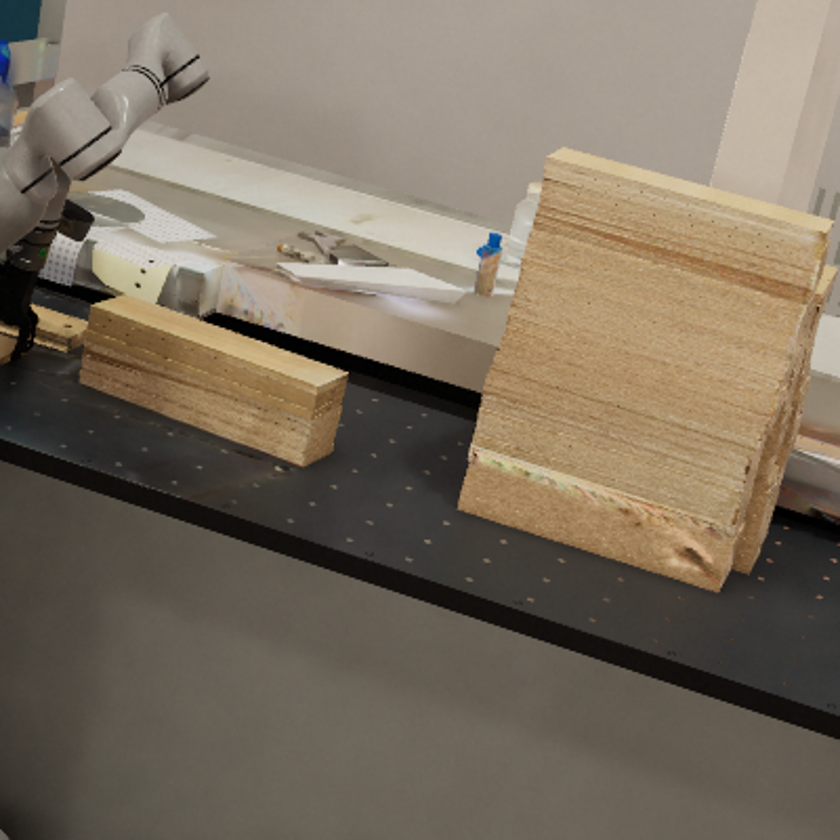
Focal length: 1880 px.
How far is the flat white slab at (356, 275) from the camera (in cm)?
308.2
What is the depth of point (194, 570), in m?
2.683
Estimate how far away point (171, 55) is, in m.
2.507
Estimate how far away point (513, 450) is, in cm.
254.7
